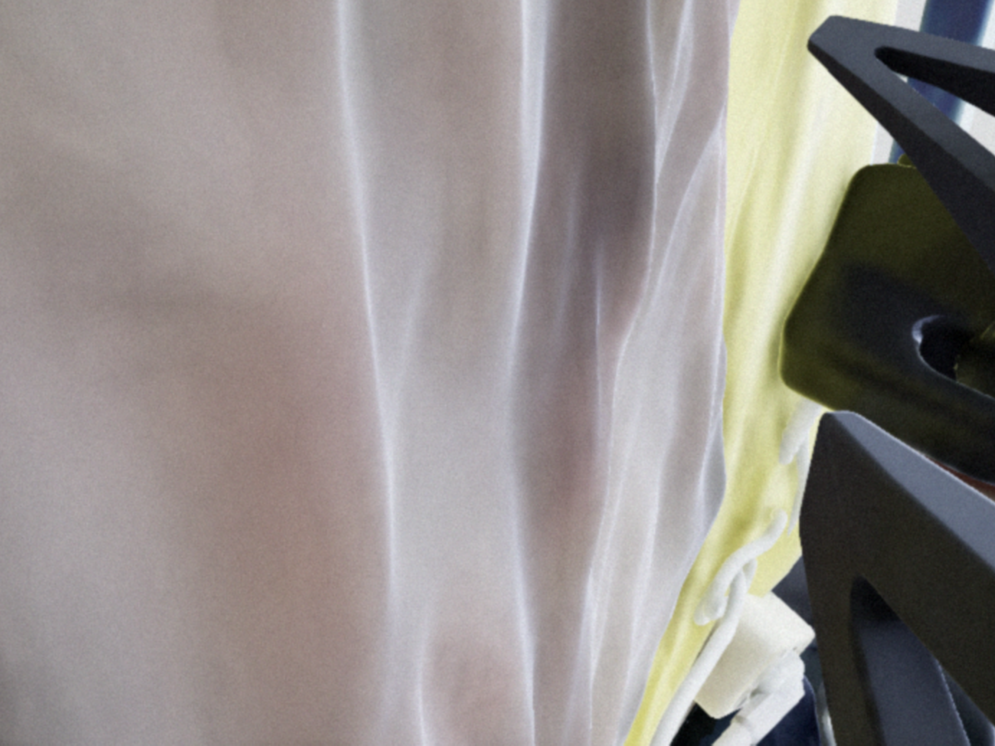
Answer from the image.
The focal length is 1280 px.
The TCP must translate sideways to align with the white cord at (706, 609), by 11 centimeters right.
Along where the gripper points, the separation between its tips and the white cord at (706, 609) is 27 centimeters.
